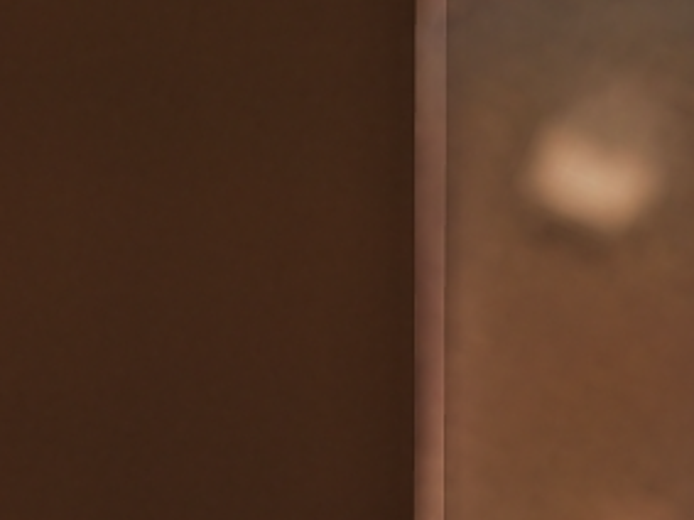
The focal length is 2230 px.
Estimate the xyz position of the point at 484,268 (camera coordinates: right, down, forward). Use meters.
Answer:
(0.006, 0.000, 0.105)

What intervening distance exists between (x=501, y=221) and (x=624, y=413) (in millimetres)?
11

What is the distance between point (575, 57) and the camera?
0.336 feet

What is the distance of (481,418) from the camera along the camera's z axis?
4.20 inches

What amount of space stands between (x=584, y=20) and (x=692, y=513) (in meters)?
0.025

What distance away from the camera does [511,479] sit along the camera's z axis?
10.7 cm

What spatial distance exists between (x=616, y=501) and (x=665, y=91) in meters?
0.020

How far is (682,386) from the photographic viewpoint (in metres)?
0.106

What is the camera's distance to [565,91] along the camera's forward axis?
103mm

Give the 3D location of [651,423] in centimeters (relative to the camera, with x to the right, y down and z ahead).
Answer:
(1.5, 0.8, 10.6)

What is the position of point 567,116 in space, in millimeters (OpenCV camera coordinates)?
(10, -7, 103)

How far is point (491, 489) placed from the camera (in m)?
0.107

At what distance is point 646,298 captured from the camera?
0.105 meters

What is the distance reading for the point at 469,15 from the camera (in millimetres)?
102

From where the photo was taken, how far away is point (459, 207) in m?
0.104
